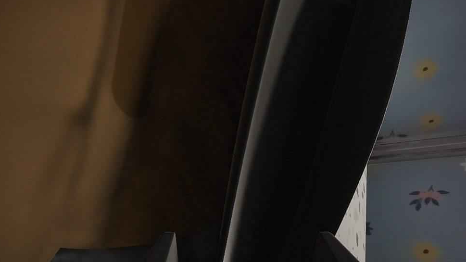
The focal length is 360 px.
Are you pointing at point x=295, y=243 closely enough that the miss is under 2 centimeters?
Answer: No.
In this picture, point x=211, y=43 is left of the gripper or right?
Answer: left
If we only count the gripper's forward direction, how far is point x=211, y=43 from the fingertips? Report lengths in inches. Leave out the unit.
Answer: 2.6
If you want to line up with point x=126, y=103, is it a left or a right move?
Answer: left
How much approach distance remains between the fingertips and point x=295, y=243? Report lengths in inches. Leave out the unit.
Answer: 1.2
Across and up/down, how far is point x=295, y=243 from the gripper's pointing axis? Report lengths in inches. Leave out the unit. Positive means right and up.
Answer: (0.9, -1.3)
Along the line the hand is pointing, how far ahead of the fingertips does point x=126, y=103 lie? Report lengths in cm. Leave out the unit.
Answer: 2.4
